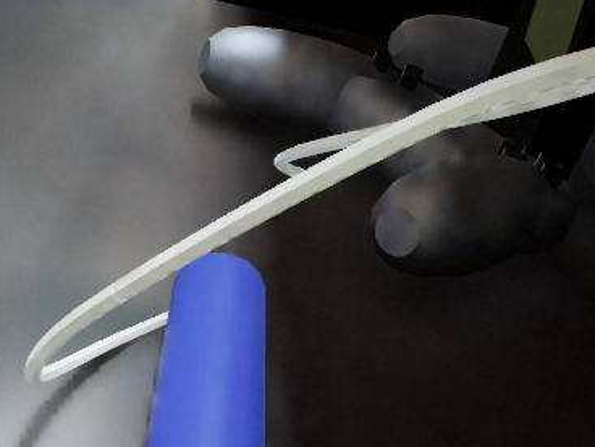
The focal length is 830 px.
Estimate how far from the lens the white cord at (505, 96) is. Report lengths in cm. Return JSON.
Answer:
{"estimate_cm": 9.6}
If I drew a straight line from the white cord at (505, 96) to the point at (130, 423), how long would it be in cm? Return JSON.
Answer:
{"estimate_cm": 12.8}
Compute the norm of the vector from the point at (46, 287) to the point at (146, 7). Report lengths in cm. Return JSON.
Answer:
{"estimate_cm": 27.3}
